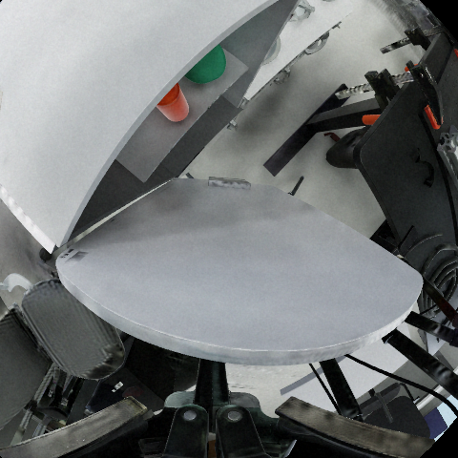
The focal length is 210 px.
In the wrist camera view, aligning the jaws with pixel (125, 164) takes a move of 13.1 cm left and 16.5 cm up.
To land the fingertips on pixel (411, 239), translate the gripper 32.2 cm right, 5.2 cm up and 14.0 cm forward.
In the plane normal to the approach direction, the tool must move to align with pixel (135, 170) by 11.4 cm left and 15.6 cm up.
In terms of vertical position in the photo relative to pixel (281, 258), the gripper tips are further down.
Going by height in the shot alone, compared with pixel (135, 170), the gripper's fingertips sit lower.
